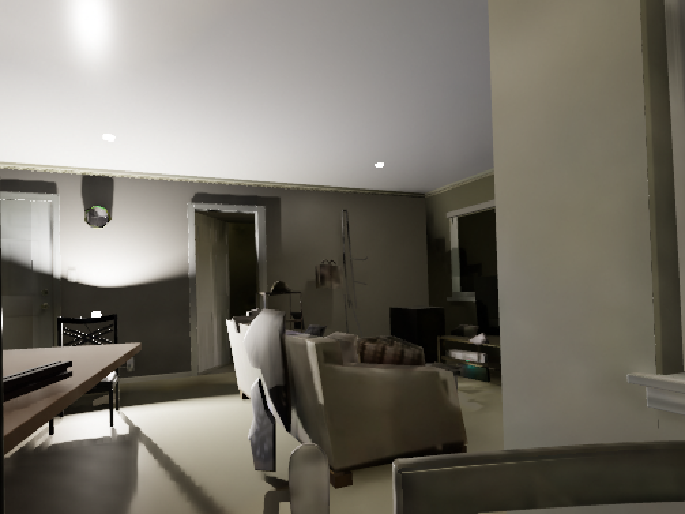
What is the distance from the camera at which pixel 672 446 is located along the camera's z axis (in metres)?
0.186

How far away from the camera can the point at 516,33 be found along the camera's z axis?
110.2 centimetres

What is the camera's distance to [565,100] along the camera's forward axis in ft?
3.196

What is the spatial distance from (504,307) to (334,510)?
1.359 m

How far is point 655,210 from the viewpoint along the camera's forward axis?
0.822m

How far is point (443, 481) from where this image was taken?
0.175m

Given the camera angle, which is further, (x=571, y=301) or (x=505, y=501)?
(x=571, y=301)

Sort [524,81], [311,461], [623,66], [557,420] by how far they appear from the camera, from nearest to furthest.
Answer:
[311,461] < [623,66] < [557,420] < [524,81]

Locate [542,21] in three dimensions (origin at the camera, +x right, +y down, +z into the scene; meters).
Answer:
(0.470, -0.554, 1.035)

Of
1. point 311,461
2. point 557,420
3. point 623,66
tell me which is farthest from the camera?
point 557,420

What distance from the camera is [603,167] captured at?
2.927 feet

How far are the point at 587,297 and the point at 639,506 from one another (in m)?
0.414

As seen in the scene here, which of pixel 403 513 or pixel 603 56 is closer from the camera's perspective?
pixel 403 513

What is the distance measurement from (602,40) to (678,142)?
27.5cm

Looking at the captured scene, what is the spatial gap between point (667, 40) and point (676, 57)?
35 mm

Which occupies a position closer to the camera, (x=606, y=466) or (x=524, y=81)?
(x=606, y=466)

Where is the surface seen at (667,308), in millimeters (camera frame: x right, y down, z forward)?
(621, 104, 819)

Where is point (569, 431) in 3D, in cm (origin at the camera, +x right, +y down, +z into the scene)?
(51.2, 39.9, 93.4)

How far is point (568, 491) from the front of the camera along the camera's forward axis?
0.177 meters

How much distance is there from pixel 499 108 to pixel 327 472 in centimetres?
117.4

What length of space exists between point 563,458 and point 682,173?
0.830 metres

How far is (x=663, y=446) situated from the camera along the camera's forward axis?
186 millimetres

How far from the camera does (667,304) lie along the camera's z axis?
819 mm
